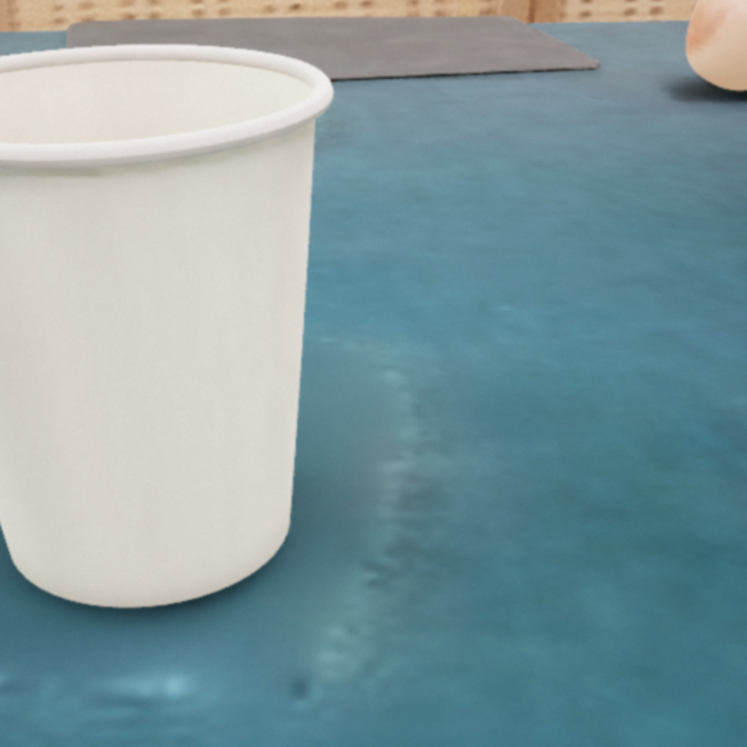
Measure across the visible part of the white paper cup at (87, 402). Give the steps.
Physical span ~ 10.1 cm
Opposite edges: (87, 47), (87, 603)
Apparent span = 603 - 47 = 556 px
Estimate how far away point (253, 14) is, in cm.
100.9
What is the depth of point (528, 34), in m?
0.683
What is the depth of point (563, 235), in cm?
35.7
